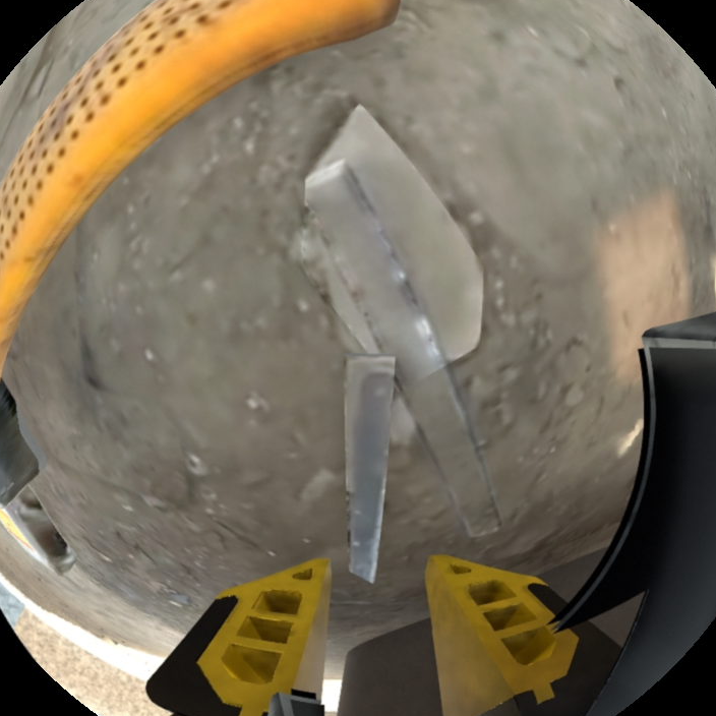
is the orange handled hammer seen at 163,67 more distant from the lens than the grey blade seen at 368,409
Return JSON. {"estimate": false}
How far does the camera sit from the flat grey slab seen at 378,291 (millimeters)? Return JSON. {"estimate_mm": 65}
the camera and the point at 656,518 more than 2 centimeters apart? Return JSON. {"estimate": false}
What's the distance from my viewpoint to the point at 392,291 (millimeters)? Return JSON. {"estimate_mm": 65}
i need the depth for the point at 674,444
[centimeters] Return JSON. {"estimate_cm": 1.0}
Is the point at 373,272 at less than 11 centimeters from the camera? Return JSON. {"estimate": true}
